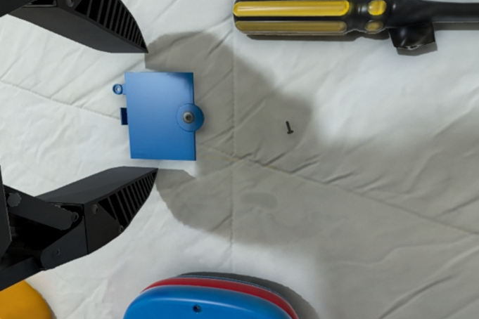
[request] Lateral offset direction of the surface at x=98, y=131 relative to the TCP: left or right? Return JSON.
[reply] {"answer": "left"}
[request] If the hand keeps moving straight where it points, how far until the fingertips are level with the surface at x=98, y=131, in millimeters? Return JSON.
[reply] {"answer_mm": 18}
